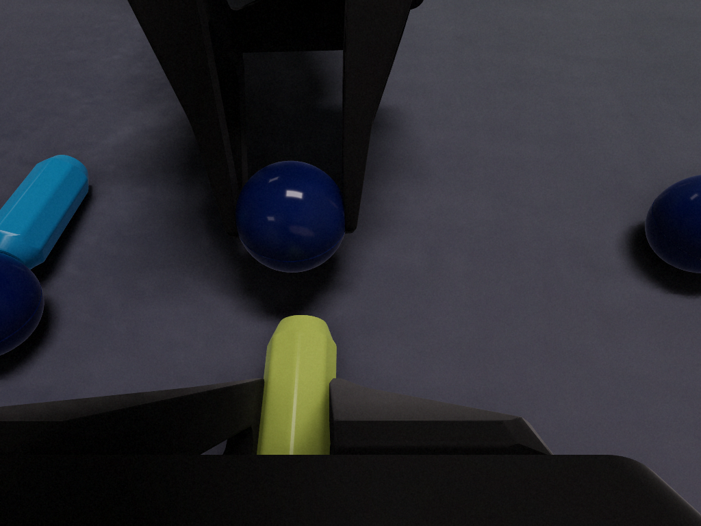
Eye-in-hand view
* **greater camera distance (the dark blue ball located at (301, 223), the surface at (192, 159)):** the surface at (192, 159)
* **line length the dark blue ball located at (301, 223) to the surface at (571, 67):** 199 millimetres
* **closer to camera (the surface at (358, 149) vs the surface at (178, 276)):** the surface at (358, 149)
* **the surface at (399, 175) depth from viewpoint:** 185 millimetres
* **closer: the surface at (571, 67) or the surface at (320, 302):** the surface at (320, 302)
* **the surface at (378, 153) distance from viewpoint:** 192 millimetres
